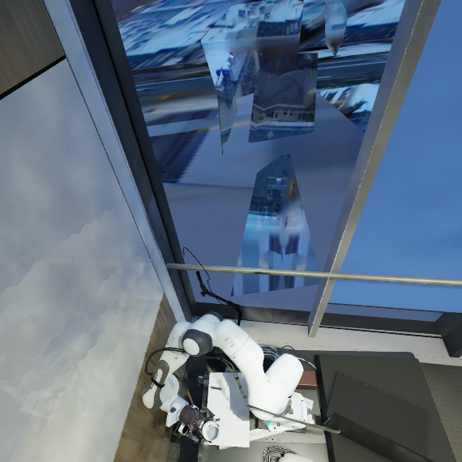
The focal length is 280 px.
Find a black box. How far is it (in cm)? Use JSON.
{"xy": [378, 370], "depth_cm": 128.3}
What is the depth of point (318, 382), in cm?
135.9
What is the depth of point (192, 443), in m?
1.947
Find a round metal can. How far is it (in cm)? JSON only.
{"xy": [209, 425], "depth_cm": 122.1}
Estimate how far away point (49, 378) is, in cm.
80.2
